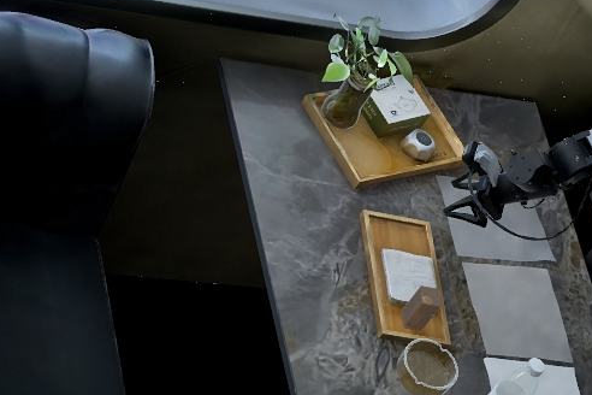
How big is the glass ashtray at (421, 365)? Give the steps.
Actual size ≈ 10.4 cm
Edges: (405, 348), (446, 390)
Apparent size = √((446 − 405)² + (390 − 348)²) = 59 px
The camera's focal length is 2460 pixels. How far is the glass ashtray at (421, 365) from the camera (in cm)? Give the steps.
Depth = focal length × actual size ÷ apparent size = 2460 × 10.4 ÷ 59 = 433.6 cm
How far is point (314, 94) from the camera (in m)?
4.67
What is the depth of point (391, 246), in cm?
453.7
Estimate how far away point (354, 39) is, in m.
4.55
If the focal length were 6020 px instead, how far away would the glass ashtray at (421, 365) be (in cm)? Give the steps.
Depth = focal length × actual size ÷ apparent size = 6020 × 10.4 ÷ 59 = 1061.2 cm
